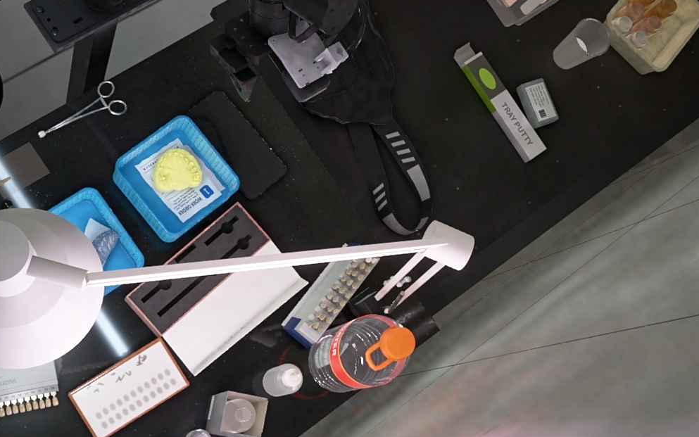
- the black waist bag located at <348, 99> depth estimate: 168 centimeters.
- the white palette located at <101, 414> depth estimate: 144 centimeters.
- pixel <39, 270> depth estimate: 91 centimeters.
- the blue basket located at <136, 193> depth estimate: 147 centimeters.
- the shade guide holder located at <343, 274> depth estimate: 154 centimeters.
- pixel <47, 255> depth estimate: 96 centimeters.
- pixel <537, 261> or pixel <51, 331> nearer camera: Pixel <51, 331>.
